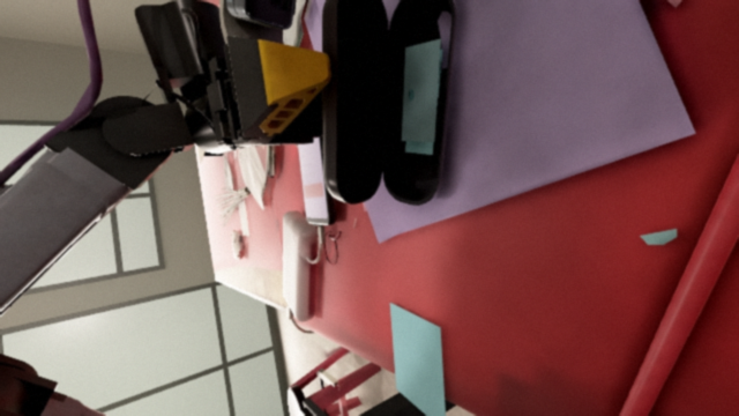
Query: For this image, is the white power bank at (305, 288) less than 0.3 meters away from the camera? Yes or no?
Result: No.
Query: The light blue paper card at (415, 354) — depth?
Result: Looks like 0.259 meters.
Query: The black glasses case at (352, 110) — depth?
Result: Around 0.216 meters.
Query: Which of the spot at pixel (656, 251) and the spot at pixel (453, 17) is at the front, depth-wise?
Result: The nearer one is the spot at pixel (656, 251).
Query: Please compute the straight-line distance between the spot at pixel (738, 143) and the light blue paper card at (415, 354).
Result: approx 0.230 meters
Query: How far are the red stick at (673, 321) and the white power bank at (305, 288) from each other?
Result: My estimate is 0.373 meters.
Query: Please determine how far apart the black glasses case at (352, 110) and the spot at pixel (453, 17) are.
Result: Looks like 0.083 meters.
